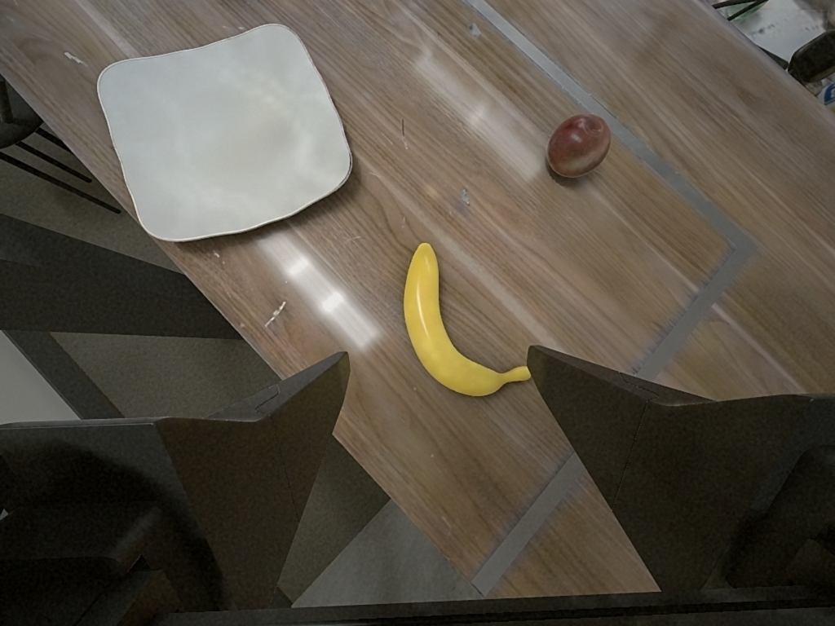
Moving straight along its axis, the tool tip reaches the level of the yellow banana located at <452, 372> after 9.4 centimeters.
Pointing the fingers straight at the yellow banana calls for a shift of 2.3 centimeters right and 6.5 centimeters down.
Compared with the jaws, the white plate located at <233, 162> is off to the left.
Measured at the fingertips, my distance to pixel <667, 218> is 36.5 centimeters.
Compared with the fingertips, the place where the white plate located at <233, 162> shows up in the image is higher.
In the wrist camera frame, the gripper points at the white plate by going up.
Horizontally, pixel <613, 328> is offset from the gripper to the right.
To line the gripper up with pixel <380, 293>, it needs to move 4.5 centimeters left.
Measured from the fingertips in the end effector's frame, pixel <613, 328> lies 20.8 centimeters right, 4.8 centimeters down and 14.9 centimeters forward.
